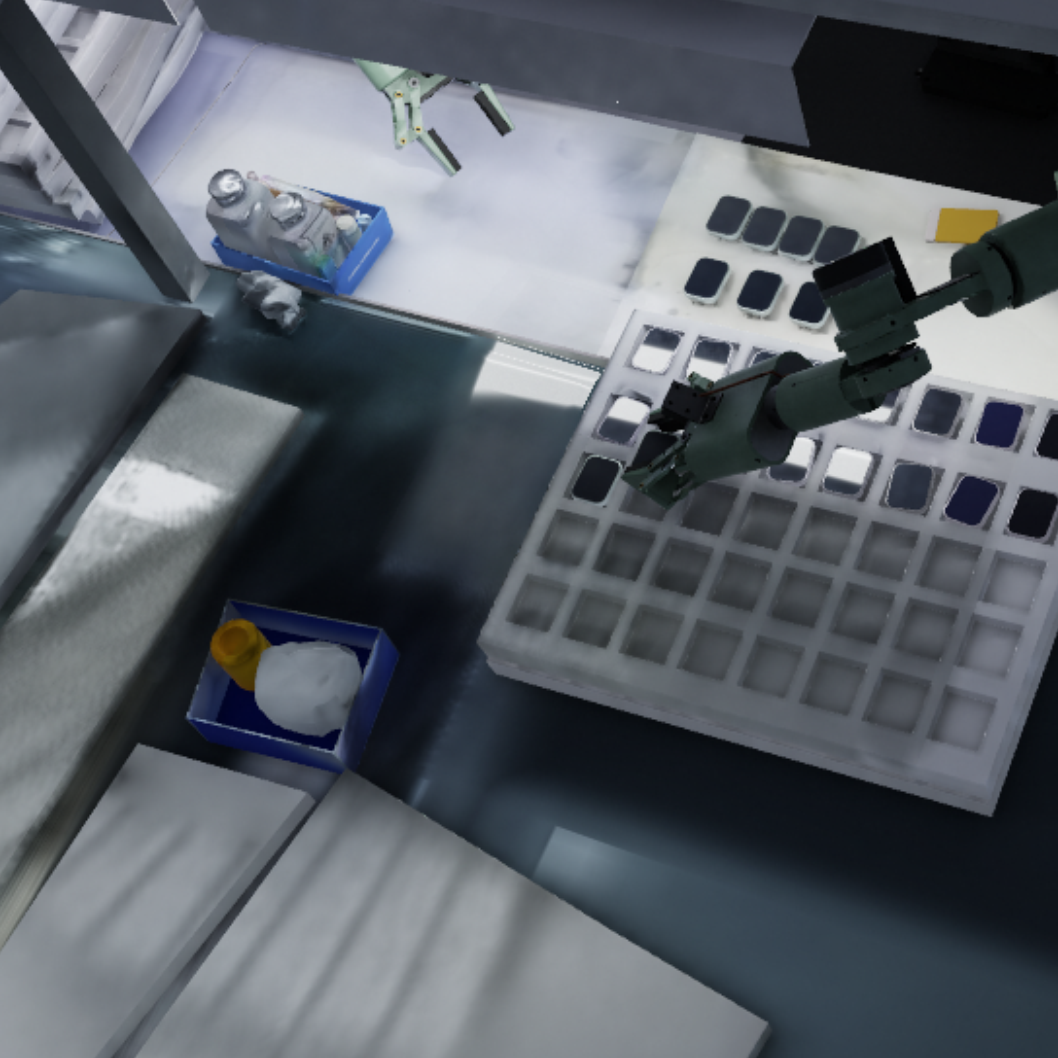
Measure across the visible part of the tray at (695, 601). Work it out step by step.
Actual size ~ 46.8 cm
Edge pixels: (560, 463), (1057, 607)
Apparent size = sqrt((1057 - 560)**2 + (607 - 463)**2) = 517 px
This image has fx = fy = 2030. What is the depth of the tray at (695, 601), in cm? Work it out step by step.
Depth = focal length * actual size / apparent size = 2030 * 46.8 / 517 = 183.8 cm
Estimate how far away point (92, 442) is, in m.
2.068
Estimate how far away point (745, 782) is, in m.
1.743
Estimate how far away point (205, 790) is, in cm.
184.5
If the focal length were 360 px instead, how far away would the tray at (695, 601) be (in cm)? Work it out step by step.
Depth = focal length * actual size / apparent size = 360 * 46.8 / 517 = 32.6 cm
